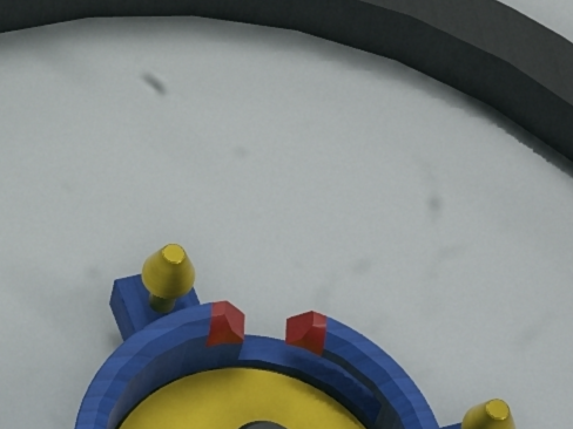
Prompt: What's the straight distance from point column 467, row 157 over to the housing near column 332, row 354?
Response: 3.1 inches

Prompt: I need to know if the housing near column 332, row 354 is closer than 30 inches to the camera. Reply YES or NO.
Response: YES

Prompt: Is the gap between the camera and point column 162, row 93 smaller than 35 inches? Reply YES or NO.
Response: YES

